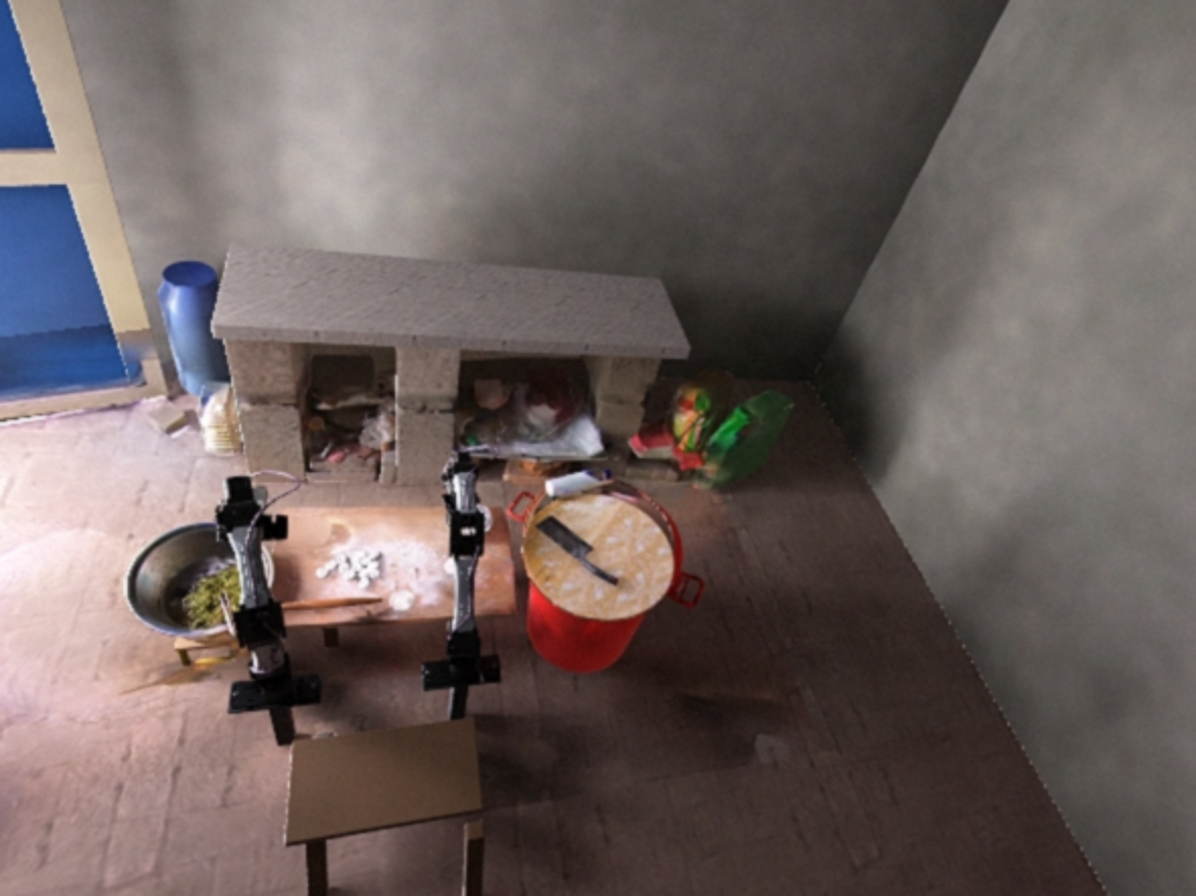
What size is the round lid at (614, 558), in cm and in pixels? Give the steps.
Physical span: about 44.3 cm
Edges: (523, 558), (673, 558)
Span in the image = 673 - 523 = 150 px
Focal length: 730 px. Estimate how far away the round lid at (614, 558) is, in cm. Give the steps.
Distance = focal length * physical span / span in the image = 730 * 44.3 / 150 = 215.6 cm
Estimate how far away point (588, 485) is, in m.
2.29
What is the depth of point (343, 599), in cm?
206.7
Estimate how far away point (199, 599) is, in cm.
197.9
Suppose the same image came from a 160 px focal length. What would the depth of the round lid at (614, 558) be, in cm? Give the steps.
Distance = focal length * physical span / span in the image = 160 * 44.3 / 150 = 47.3 cm
